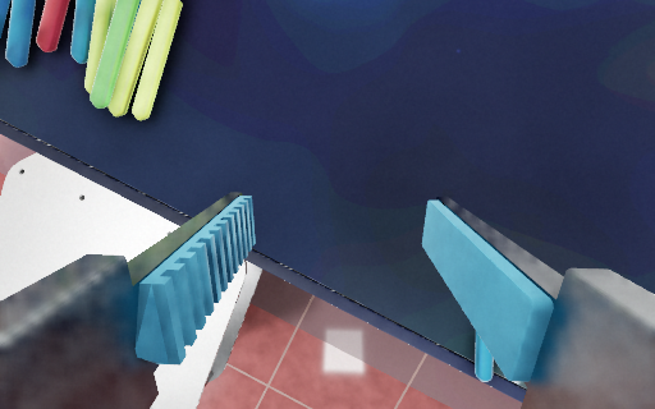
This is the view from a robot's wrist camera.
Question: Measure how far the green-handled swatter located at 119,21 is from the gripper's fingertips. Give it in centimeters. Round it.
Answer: About 23 cm

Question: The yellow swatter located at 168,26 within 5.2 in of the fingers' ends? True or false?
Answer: False

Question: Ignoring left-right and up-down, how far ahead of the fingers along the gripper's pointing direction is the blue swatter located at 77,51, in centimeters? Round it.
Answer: About 15 cm

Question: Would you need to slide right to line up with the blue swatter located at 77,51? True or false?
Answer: False

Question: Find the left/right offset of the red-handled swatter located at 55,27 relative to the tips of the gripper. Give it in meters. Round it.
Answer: 0.22 m to the left

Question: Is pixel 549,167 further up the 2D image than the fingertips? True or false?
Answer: True

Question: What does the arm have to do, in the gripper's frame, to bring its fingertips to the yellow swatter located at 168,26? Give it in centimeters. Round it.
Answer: 13 cm to the left; 9 cm up; 15 cm forward

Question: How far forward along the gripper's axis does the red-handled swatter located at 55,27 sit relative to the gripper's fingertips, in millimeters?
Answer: About 162 mm

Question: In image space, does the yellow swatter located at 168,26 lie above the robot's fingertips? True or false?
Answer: True

